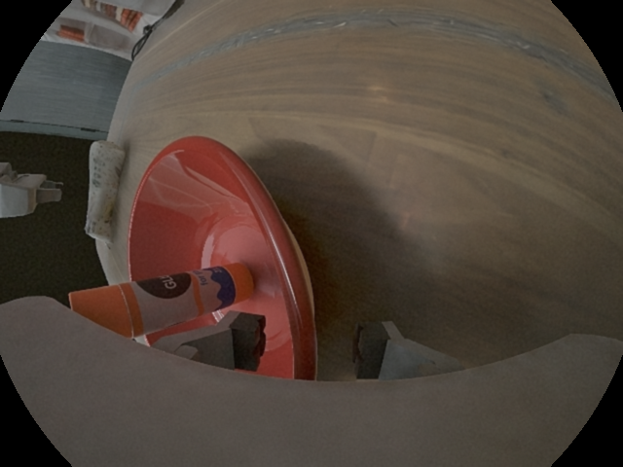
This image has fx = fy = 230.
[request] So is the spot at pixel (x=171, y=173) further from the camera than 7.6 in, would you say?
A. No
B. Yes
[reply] A. No
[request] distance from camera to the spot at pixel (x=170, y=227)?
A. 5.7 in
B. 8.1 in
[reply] A. 5.7 in
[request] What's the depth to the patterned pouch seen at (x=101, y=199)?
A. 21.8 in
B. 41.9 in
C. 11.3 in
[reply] C. 11.3 in
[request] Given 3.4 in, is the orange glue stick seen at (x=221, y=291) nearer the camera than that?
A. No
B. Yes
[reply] A. No
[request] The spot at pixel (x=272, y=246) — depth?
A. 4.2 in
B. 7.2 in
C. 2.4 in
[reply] C. 2.4 in
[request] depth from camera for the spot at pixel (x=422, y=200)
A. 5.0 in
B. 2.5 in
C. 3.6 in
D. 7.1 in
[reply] C. 3.6 in
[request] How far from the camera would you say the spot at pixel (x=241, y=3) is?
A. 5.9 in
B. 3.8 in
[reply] A. 5.9 in
